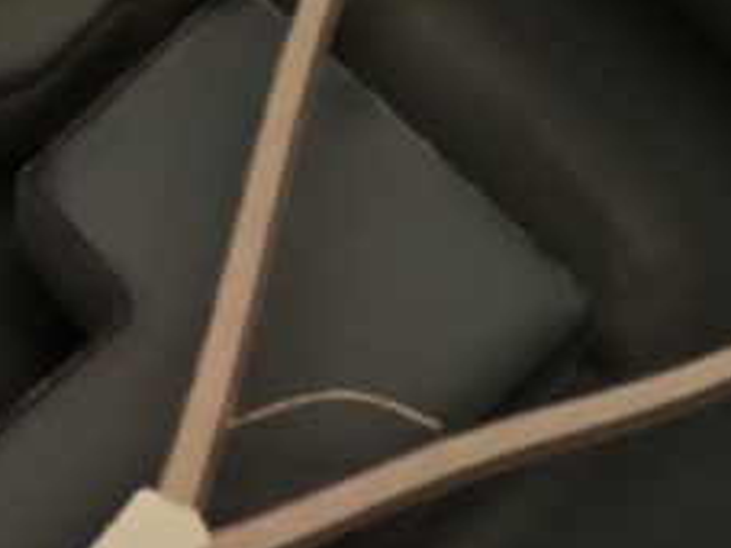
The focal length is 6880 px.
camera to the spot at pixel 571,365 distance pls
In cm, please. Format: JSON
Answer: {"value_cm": 51.7}
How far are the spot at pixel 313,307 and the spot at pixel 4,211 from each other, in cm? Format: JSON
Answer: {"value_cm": 3.2}
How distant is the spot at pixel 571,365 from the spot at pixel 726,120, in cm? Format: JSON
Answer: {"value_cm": 2.6}
